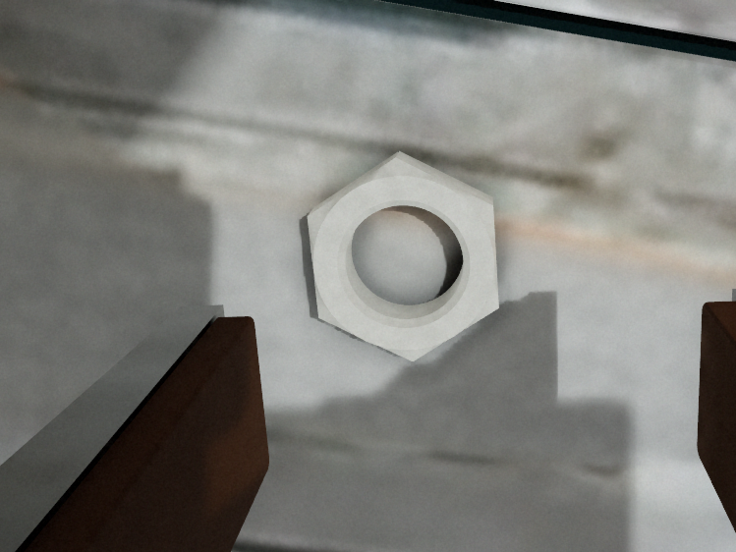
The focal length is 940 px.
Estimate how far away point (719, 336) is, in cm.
7.7
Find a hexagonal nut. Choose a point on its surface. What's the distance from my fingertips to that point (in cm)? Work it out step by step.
Where the fingertips would meet: at (480, 384), depth ~ 8.6 cm
Hexagonal nut: at (330, 234), depth ~ 12.0 cm
Forward = object depth - fingertip depth = 12.0 - 8.6 = 3.4 cm
Right of the fingertips ~ -2.0 cm
Down from the fingertips ~ -1.5 cm
Straight-line distance = sqrt(forward**2 + right**2 + down**2) = sqrt(3.4**2 + (-2.0)**2 + (-1.5)**2) = 4.2 cm
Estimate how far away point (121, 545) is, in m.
0.05
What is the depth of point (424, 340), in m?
0.12
